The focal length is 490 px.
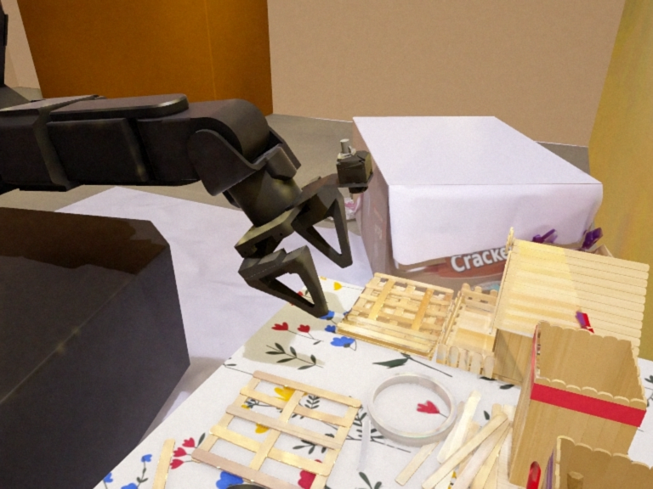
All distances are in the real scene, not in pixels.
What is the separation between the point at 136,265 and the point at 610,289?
1.669 ft

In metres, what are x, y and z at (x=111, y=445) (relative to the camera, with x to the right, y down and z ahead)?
(-0.245, 0.229, 0.554)

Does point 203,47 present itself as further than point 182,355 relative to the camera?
Yes

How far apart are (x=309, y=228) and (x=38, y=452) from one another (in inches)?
13.04

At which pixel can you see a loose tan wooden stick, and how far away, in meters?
[168,445], 0.415 meters

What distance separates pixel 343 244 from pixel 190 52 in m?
1.624

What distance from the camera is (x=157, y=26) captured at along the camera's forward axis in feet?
6.134

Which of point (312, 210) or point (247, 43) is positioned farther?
point (247, 43)

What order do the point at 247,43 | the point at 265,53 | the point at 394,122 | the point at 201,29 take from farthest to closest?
1. the point at 265,53
2. the point at 247,43
3. the point at 201,29
4. the point at 394,122

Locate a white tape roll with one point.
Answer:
[405,377]

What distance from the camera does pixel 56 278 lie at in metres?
0.564

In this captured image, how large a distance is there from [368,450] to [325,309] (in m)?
0.126

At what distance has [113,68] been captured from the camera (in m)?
2.047

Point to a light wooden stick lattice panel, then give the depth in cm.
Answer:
[241,471], 39.0 cm

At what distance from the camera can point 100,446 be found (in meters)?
0.533

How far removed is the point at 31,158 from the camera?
0.489 metres

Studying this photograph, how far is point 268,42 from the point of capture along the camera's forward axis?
2165mm

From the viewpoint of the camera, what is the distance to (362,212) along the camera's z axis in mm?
1124

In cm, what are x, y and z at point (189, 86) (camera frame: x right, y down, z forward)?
(-54.5, -62.9, 192.8)

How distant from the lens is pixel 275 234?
16.49 inches
